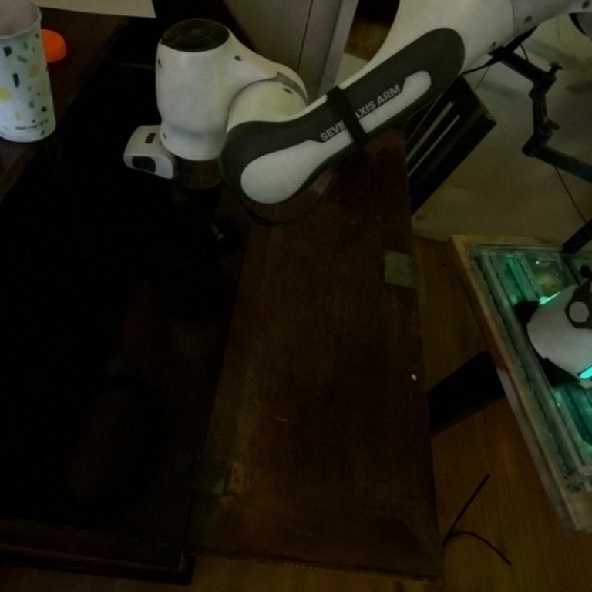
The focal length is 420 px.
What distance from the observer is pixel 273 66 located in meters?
0.47

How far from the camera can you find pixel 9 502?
47.7 cm

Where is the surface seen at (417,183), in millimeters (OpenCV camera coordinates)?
(369, -341, 1277)

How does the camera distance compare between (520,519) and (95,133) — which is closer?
(95,133)

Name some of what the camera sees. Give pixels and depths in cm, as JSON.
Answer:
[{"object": "chair", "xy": [421, 190], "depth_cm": 122.4}]

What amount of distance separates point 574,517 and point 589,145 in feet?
4.68

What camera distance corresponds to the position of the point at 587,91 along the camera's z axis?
1401 millimetres

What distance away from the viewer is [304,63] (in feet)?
4.64

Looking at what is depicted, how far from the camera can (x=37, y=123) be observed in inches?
16.83

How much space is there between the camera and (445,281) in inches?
75.15

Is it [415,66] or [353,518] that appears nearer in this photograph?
[415,66]

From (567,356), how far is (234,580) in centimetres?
101.7

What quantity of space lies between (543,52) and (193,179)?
4.401ft

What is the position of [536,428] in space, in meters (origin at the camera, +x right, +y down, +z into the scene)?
(0.424, 0.235, 0.743)

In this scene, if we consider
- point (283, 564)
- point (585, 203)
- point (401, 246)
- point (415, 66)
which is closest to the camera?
point (415, 66)

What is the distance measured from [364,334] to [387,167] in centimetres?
46.2

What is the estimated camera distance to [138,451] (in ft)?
1.75

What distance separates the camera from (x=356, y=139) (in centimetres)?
41.8
